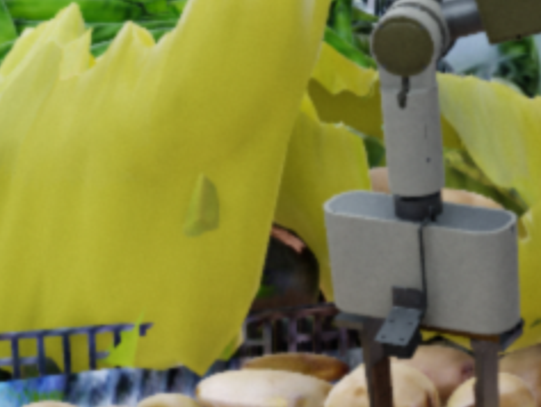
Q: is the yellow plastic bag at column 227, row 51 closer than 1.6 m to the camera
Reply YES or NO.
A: NO.
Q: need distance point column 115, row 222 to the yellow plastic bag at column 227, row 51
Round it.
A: 0.2 m.
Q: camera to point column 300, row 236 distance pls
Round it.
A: 2.4 m.
